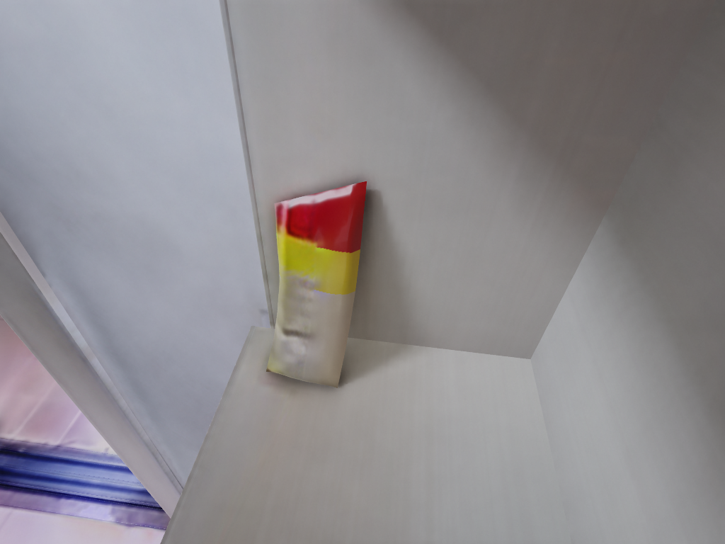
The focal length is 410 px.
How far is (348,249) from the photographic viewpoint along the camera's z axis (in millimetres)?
323

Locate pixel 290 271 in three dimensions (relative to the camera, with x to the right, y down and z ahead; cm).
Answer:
(-6.0, 0.0, 34.2)

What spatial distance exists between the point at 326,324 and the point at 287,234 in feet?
0.28

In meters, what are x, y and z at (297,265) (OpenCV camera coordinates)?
(-0.054, -0.006, 0.338)

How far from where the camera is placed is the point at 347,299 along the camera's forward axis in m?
0.34

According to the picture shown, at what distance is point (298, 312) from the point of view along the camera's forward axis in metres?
0.36

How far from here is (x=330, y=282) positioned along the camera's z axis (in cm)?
33.7

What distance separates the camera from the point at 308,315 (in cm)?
35.4

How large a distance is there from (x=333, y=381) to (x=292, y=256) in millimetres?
128

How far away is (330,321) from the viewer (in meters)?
0.35

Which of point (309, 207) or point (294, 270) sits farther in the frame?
point (294, 270)

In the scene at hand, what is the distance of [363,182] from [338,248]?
0.06 m

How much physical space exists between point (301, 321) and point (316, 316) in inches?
0.60

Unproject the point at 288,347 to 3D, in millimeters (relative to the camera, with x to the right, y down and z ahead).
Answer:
(-67, 68, 372)

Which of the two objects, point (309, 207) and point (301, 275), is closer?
point (309, 207)

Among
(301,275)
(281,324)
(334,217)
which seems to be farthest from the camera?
(281,324)

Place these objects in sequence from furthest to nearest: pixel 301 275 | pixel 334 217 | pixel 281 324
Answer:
pixel 281 324 > pixel 301 275 > pixel 334 217

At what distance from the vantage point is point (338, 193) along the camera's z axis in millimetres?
311

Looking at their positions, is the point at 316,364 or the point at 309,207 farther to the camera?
the point at 316,364

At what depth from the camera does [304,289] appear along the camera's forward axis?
0.34 m

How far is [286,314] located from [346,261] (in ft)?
0.25

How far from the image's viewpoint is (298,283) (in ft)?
1.13

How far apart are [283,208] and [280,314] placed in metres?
0.10
